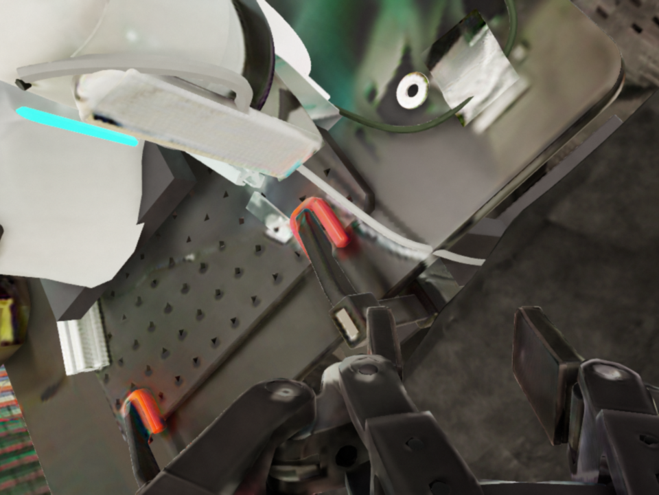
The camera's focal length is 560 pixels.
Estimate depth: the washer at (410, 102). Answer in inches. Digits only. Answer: 13.3
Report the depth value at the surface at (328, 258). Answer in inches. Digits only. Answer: 13.0
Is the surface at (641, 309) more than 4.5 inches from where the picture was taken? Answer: yes
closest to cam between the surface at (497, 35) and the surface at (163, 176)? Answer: surface at (497, 35)
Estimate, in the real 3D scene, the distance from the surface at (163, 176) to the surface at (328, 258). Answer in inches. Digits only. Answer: 5.3
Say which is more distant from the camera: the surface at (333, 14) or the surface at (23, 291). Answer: surface at (23, 291)
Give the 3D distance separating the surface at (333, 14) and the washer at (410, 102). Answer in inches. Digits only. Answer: 3.6
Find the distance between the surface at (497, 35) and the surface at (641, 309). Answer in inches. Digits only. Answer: 6.6
